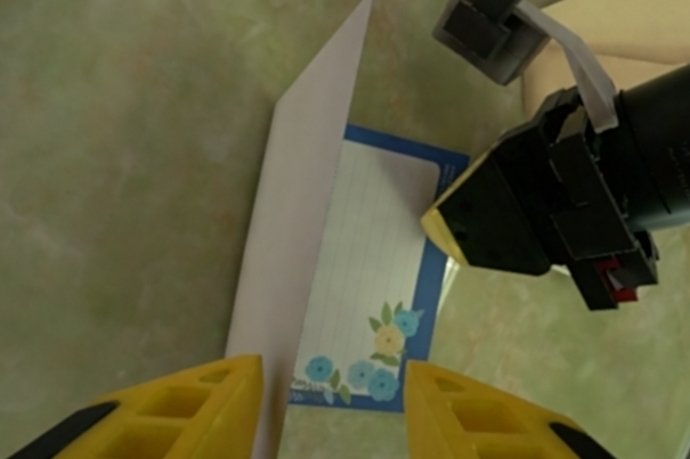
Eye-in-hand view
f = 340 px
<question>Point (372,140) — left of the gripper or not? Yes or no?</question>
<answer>no</answer>
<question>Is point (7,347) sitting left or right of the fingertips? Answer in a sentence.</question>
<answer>To line up with point (7,347), the gripper must shift left.</answer>
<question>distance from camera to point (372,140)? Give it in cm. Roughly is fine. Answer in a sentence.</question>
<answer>The range from the camera to point (372,140) is 20 centimetres.</answer>
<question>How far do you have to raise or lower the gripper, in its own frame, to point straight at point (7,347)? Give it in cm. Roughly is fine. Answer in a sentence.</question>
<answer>For the arm to point straight at point (7,347), its up/down shift in gripper coordinates is 5 centimetres down.</answer>
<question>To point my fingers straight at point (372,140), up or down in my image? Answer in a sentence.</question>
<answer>The gripper, to aim squarely at point (372,140), must move in the image up.</answer>
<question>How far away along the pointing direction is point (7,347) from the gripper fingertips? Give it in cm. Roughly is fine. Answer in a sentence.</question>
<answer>Along where the gripper points, the separation between its tips and point (7,347) is 6 centimetres.</answer>
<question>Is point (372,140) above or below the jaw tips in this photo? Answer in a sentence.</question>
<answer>Point (372,140) appears above the jaw tips in the photo.</answer>
